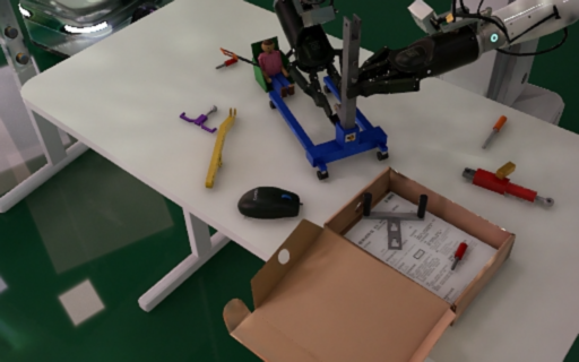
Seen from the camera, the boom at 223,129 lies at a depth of 1.2 m.
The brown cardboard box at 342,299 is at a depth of 0.9 m.
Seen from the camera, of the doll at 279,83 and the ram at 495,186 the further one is the doll.
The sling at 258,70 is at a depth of 1.3 m.
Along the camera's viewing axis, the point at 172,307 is 1.9 m out.
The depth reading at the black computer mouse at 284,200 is 1.1 m.
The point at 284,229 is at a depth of 1.1 m.
